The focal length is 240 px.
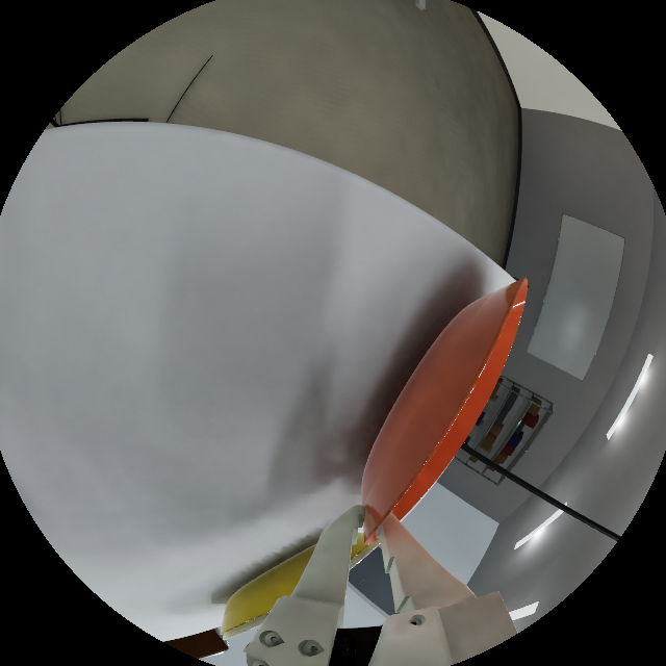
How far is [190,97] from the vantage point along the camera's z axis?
369 millimetres

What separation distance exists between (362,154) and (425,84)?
847 millimetres

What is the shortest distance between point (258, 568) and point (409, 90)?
5.607 ft

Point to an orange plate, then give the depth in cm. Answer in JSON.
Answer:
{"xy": [445, 388], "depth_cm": 7.4}

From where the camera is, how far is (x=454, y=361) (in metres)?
0.079

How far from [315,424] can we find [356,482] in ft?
0.299

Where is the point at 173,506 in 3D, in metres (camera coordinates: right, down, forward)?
(-0.048, 0.052, 0.048)

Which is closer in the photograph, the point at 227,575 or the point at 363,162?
the point at 227,575

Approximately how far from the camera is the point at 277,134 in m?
0.599

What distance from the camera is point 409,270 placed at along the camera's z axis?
0.078m

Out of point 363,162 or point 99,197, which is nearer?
point 99,197

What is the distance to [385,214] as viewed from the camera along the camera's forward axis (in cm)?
6.1

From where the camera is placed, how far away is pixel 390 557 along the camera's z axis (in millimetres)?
61

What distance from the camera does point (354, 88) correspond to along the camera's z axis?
2.134ft

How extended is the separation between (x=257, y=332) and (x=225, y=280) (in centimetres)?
1.4

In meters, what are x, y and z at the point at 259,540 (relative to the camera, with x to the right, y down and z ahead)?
(-0.039, 0.109, 0.091)

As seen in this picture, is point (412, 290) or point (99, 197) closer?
point (99, 197)

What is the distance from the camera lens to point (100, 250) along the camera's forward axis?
2.3cm
